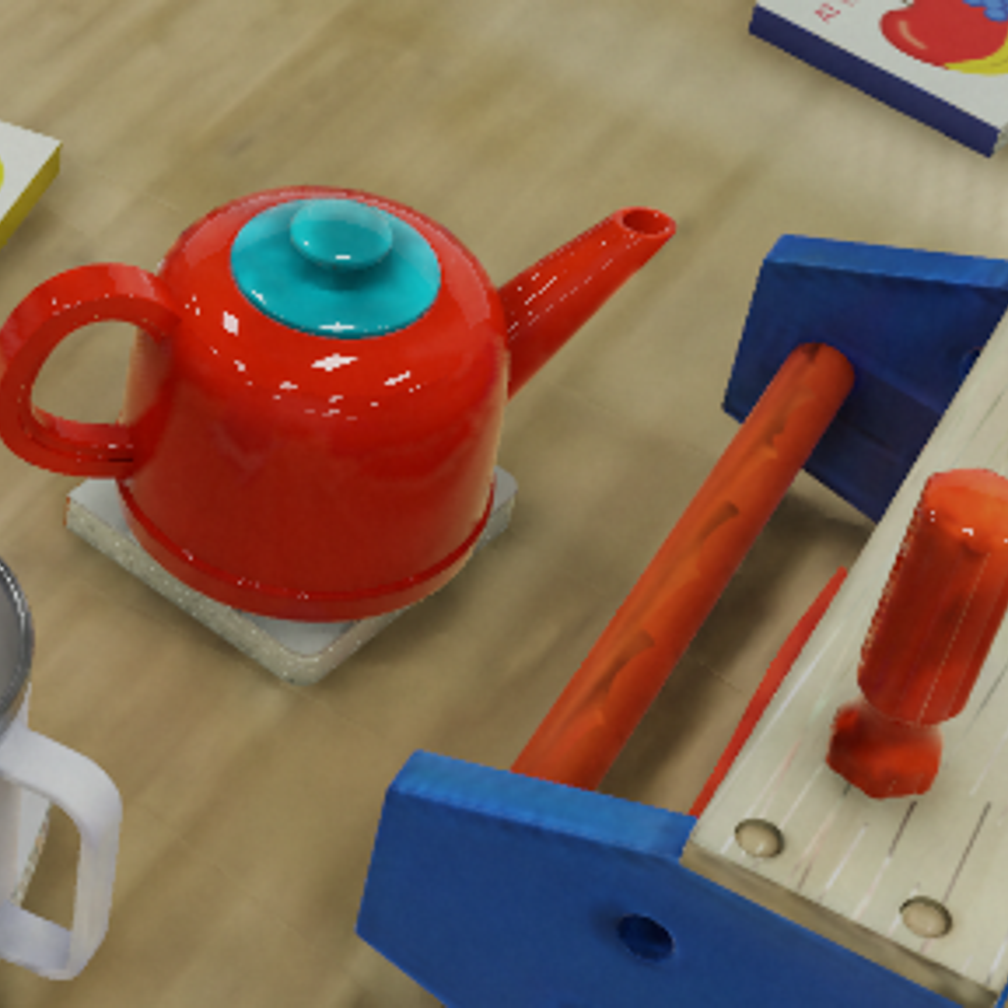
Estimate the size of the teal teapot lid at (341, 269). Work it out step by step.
Physical span ≈ 5.6 cm
Opposite edges: (231, 269), (441, 269)
Span in the image = 441 - 231 = 210 px
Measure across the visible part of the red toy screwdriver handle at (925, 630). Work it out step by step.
Physical span ≈ 2.4 cm
Opposite edges: (875, 611), (986, 655)
Span in the image = √((986 - 875)² + (655 - 611)²) = 119 px
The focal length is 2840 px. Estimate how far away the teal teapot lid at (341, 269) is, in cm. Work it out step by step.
Distance from the camera = focal length × physical span / span in the image = 2840 × 5.6 / 210 = 75.7 cm
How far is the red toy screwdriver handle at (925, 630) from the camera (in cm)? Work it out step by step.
Distance from the camera = focal length × physical span / span in the image = 2840 × 2.4 / 119 = 57.3 cm
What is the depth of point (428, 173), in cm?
95.3
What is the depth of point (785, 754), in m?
0.619
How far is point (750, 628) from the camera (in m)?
0.813
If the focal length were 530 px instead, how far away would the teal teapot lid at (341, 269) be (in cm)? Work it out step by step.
Distance from the camera = focal length × physical span / span in the image = 530 × 5.6 / 210 = 14.1 cm
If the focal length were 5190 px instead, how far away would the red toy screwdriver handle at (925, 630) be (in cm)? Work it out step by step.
Distance from the camera = focal length × physical span / span in the image = 5190 × 2.4 / 119 = 104.7 cm
